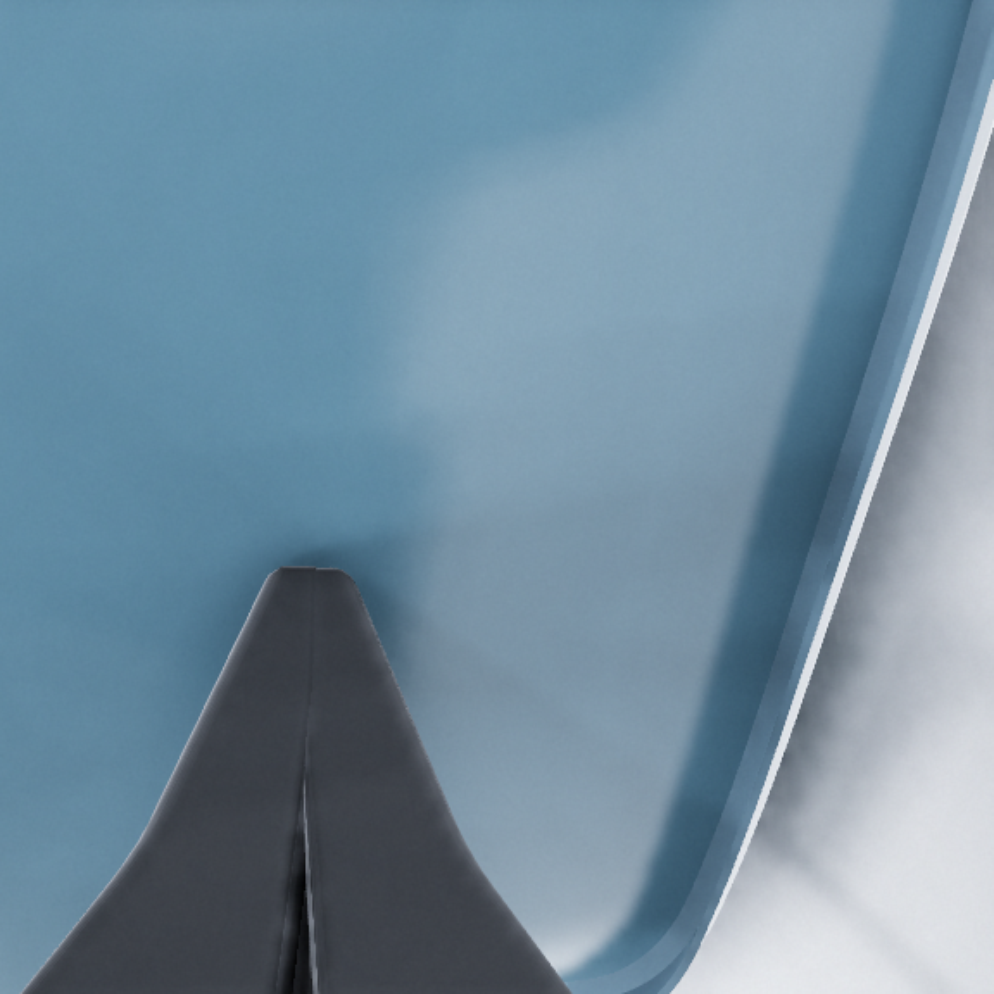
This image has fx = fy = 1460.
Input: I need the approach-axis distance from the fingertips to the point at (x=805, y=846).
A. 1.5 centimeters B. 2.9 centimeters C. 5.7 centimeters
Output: A.
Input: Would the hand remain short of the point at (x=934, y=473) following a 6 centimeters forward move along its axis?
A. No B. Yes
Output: A.
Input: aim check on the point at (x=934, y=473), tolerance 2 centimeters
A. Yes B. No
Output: B.
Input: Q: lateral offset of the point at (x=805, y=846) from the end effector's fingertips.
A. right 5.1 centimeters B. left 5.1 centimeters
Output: A.
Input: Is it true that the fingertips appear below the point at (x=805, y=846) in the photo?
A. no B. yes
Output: A.
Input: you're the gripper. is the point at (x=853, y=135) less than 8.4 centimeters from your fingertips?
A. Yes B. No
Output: A.
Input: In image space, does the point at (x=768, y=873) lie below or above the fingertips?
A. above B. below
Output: B.
